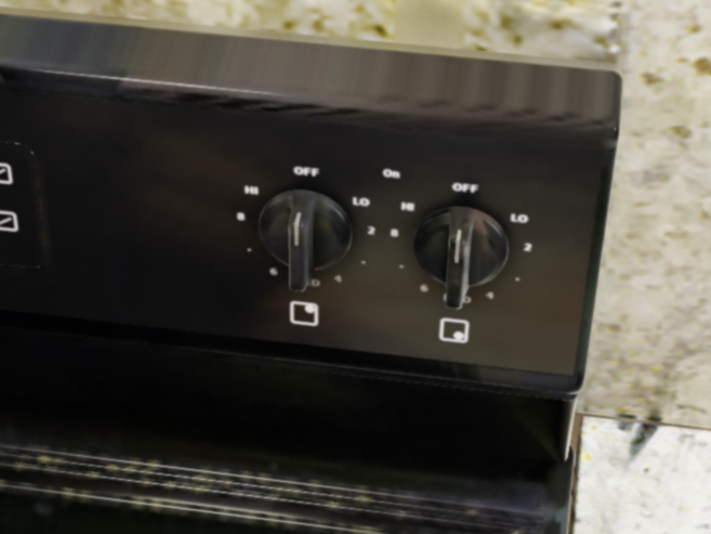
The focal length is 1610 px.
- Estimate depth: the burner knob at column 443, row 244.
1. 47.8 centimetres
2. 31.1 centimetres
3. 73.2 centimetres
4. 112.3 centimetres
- 3.
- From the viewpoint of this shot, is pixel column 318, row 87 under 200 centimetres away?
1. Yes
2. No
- 1.
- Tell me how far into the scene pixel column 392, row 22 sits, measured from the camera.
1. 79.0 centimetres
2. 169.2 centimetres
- 1.
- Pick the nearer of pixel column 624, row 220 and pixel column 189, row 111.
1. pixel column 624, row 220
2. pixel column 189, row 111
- 2.
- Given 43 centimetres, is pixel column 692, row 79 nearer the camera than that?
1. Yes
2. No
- 2.
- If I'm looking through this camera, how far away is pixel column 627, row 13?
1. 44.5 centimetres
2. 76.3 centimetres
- 2.
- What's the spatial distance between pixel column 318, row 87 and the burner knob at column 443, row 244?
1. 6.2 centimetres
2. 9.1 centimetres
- 2.
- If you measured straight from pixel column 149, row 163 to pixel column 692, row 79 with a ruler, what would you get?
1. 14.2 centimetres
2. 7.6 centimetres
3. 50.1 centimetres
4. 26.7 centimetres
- 4.
